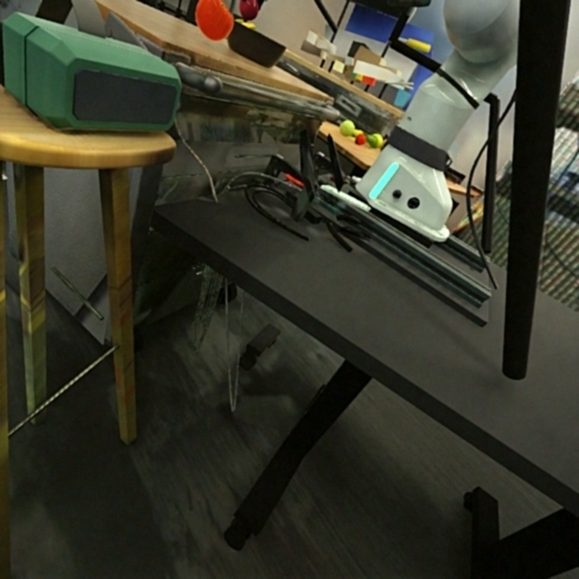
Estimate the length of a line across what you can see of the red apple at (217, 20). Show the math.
Real span ~ 7.9 cm
Edge pixels: (196, 20), (233, 20)
Span in pixels = 233 - 196 = 37 px
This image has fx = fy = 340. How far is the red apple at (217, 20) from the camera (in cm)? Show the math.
Distance from the camera = focal length * real span / span in pixels = 340 * 7.9 / 37 = 72.6 cm
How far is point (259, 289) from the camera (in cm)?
41.9
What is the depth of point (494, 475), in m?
1.362
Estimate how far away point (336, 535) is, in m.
0.942
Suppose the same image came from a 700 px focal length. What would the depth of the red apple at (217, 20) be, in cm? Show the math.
Distance from the camera = focal length * real span / span in pixels = 700 * 7.9 / 37 = 149.5 cm
